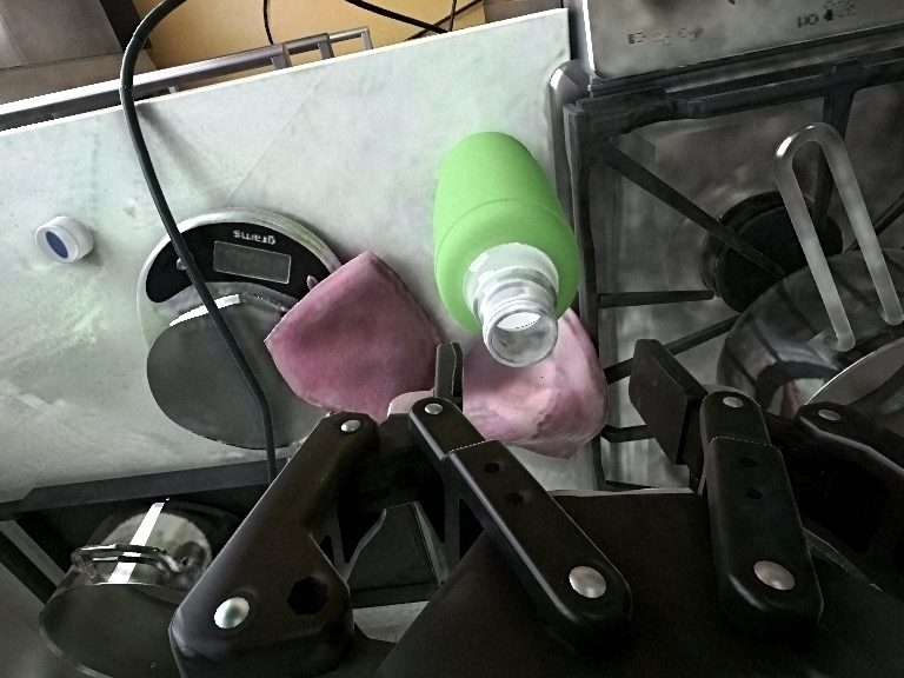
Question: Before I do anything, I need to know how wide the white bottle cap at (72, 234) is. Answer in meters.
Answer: My estimate is 0.03 m.

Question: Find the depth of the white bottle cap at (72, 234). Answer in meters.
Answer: 0.36 m.

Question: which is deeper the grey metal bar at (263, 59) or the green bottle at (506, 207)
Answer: Probably the grey metal bar.

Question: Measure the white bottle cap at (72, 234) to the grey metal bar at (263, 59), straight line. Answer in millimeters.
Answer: It's about 185 mm.

